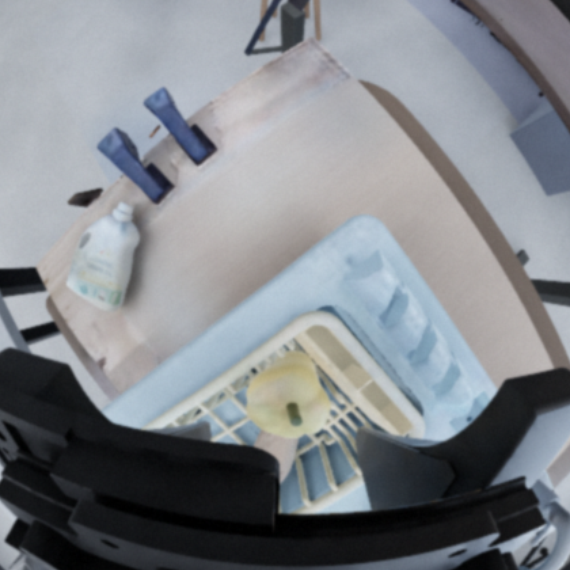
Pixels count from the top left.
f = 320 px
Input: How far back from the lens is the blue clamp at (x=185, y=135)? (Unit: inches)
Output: About 9.3 inches.
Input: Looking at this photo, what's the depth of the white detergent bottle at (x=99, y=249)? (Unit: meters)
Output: Estimated at 0.250 meters.
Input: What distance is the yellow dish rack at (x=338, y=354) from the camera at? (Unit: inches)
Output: I'd say 9.2 inches.
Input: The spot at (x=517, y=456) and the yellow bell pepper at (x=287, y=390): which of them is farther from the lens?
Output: The more distant is the yellow bell pepper at (x=287, y=390).
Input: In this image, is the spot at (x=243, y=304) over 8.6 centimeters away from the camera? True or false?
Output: true
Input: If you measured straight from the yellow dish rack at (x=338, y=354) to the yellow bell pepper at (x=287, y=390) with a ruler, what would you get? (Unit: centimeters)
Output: The distance is about 6.8 centimeters.
